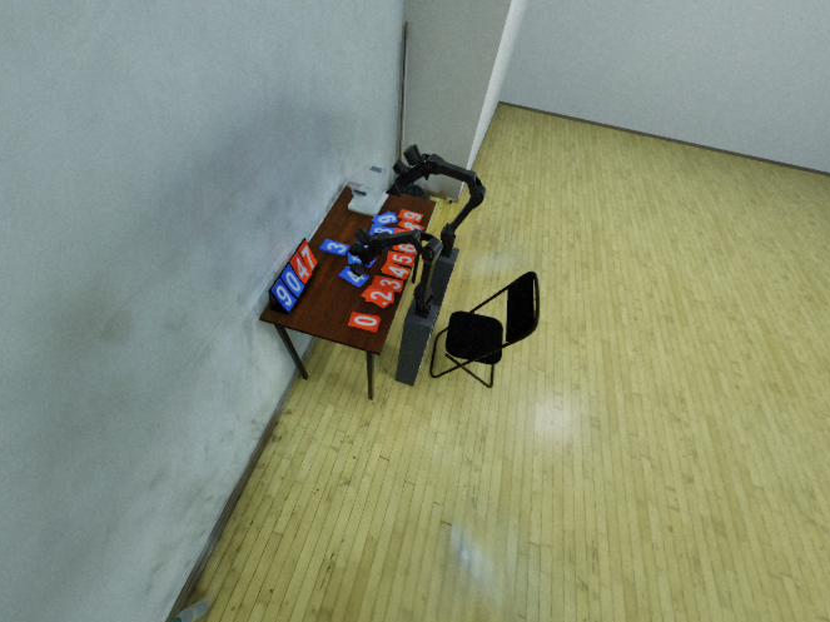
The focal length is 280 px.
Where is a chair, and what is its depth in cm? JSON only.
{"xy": [487, 348], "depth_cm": 178.1}
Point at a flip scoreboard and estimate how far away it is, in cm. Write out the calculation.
Position in the image: (302, 272)
Endpoints: (273, 310), (311, 249)
Apparent size = √((311 − 273)² + (310 − 249)²) = 72 px
Actual size ≈ 37.1 cm
Distance = focal length × actual size ÷ apparent size = 280 × 37.1 ÷ 72 = 144.3 cm
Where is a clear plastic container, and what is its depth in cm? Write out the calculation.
Position in the image: (367, 180)
Endpoints: (358, 203), (372, 164)
Apparent size = √((372 − 358)² + (203 − 164)²) = 41 px
Actual size ≈ 25.6 cm
Distance = focal length × actual size ÷ apparent size = 280 × 25.6 ÷ 41 = 174.8 cm
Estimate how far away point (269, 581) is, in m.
1.45
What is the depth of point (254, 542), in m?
1.52
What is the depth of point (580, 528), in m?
1.64
